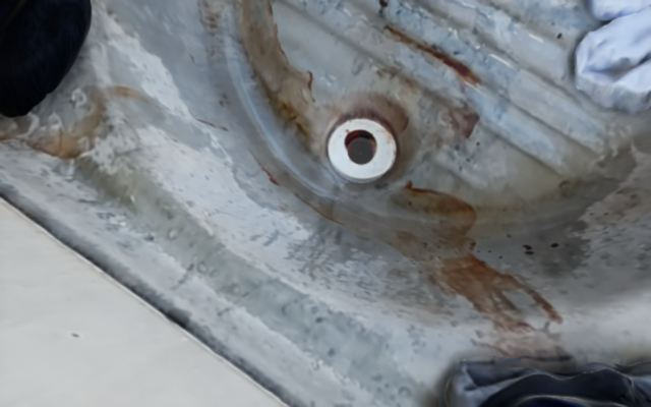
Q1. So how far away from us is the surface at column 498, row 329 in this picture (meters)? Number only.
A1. 0.284

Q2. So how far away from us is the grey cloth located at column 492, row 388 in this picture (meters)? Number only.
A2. 0.262

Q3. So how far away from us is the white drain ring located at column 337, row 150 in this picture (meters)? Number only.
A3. 0.459

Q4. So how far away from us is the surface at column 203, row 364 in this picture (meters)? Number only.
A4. 0.231

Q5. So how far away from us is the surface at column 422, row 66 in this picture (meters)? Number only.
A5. 0.416

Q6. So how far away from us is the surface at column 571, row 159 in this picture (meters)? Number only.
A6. 0.403

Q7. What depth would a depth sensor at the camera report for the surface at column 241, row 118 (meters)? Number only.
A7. 0.444

